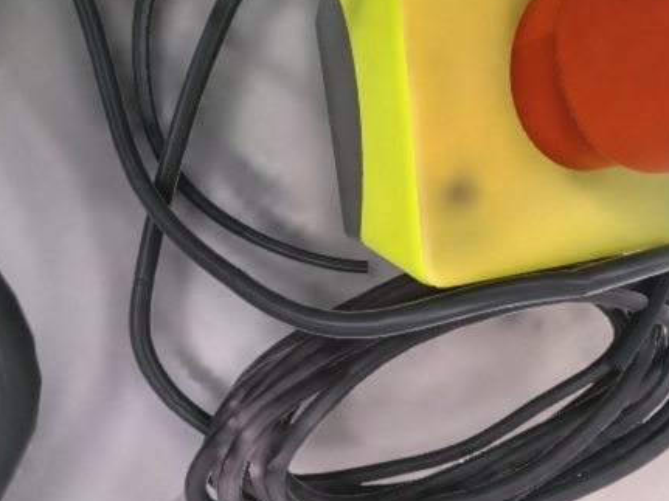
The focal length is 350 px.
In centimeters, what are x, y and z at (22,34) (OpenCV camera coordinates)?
(-8.2, -5.5, 9.7)

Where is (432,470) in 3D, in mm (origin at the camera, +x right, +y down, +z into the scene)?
(43, 98, 143)

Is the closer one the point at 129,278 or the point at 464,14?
the point at 464,14

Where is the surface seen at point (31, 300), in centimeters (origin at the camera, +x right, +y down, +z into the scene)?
(-8.7, 1.5, 9.8)

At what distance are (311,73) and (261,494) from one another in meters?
0.12

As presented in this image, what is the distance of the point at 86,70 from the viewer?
10.0 centimetres

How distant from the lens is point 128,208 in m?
0.10

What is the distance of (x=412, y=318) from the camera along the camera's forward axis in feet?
0.20

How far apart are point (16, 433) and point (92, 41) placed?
0.318ft

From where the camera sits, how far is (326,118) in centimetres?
11.5

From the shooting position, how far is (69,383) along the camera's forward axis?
10.0 centimetres

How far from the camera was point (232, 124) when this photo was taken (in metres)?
0.11

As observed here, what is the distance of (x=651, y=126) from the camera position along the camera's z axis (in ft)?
0.15

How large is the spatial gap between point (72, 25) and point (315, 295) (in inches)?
3.92

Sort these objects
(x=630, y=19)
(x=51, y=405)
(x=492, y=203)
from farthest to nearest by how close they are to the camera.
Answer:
(x=51, y=405)
(x=492, y=203)
(x=630, y=19)

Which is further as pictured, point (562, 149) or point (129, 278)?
point (129, 278)

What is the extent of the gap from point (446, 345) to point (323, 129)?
3.79 inches

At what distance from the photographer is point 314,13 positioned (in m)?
0.11

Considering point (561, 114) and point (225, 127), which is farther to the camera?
point (225, 127)

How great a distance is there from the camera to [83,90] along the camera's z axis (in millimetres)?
100

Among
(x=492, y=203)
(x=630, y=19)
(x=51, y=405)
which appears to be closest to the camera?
(x=630, y=19)

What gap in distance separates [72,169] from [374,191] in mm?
85

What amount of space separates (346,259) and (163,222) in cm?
5.4
